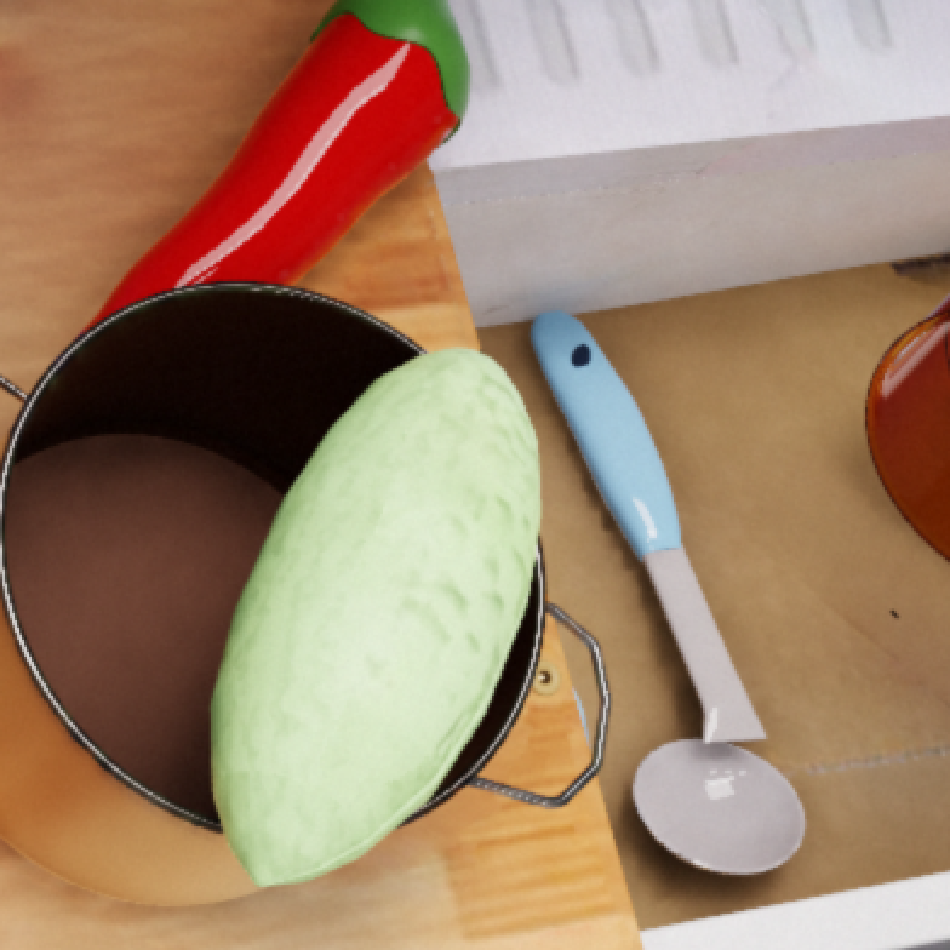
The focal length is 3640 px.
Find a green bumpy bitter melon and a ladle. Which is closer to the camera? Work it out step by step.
Green bumpy bitter melon: pixel (345, 672), depth ≈ 56.9 cm
Ladle: pixel (757, 825), depth ≈ 79.0 cm
Comparison: 56.9 < 79.0
Answer: green bumpy bitter melon
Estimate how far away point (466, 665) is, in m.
0.577
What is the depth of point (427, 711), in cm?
57.2
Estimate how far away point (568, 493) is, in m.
0.823
